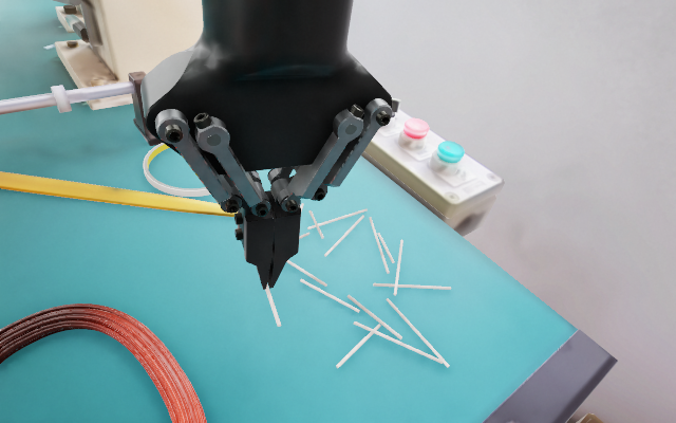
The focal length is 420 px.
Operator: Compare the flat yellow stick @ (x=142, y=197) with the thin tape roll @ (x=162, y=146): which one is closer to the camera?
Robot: The flat yellow stick
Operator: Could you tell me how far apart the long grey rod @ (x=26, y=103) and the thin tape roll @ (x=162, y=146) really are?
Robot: Around 100 millimetres
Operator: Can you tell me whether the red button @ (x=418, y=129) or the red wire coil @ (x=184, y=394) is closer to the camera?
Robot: The red wire coil
